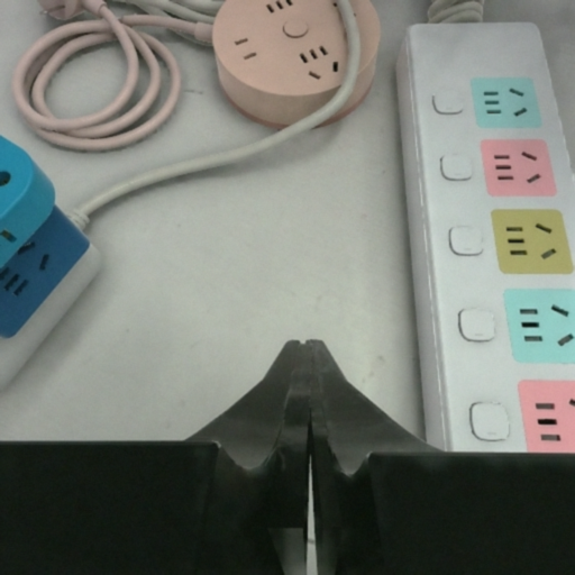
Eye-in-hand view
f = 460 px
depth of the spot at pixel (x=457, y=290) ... 0.213 m
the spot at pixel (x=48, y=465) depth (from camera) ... 0.030 m
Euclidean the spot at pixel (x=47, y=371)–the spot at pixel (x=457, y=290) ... 0.209 m
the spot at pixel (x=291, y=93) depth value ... 0.259 m
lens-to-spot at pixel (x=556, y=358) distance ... 0.200 m
